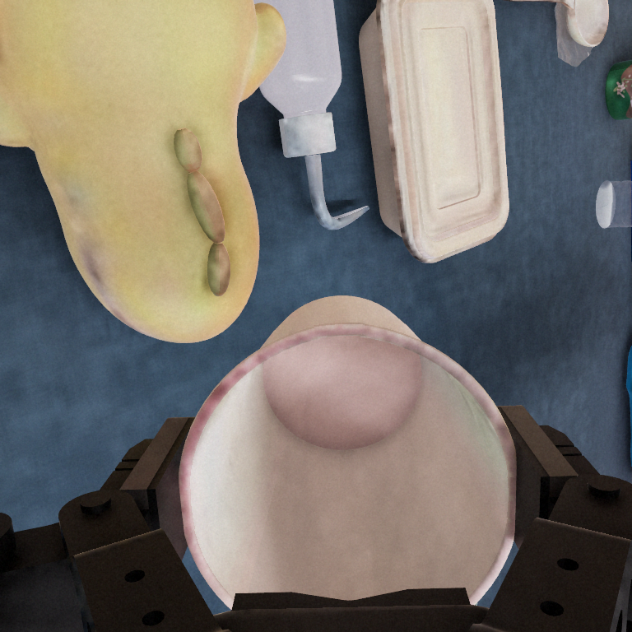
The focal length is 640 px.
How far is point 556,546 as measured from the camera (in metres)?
0.08

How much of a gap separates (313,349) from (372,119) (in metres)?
0.27

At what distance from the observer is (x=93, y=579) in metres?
0.08

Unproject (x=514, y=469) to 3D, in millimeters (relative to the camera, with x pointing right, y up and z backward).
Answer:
(40, -31, -127)

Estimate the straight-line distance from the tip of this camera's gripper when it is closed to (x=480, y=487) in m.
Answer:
0.03

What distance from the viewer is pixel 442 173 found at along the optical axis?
1.455ft

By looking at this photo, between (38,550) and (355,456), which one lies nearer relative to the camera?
(38,550)

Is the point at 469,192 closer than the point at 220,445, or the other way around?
the point at 220,445

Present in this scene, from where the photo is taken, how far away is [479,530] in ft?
0.47

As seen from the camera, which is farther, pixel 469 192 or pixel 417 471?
pixel 469 192

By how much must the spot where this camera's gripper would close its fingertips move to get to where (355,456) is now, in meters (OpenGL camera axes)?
(0.006, -0.014, -0.057)

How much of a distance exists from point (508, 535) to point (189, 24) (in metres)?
0.22

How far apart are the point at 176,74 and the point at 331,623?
0.23 metres

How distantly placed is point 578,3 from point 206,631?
0.70 m

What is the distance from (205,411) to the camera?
12.6 cm

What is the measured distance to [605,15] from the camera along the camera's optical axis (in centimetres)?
62.8

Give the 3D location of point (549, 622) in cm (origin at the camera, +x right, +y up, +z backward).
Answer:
(2.5, -3.3, -6.9)

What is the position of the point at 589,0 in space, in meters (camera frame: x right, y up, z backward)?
(0.268, 0.309, -0.624)

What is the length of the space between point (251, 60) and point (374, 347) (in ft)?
0.54

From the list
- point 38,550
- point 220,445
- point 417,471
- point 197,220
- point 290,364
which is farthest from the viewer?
point 197,220

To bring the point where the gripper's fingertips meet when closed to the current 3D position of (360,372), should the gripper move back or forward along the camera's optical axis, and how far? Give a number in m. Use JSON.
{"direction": "forward", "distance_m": 0.055}

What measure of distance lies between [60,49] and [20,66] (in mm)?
16

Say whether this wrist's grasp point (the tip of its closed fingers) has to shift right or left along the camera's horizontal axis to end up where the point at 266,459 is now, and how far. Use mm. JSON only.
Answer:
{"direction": "left", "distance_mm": 21}

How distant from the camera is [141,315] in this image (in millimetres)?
283

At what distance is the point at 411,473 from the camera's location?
18.6cm

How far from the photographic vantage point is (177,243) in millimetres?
266

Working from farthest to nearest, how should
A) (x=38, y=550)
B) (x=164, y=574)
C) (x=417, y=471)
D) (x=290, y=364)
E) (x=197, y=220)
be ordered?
(x=197, y=220) > (x=290, y=364) > (x=417, y=471) > (x=38, y=550) > (x=164, y=574)
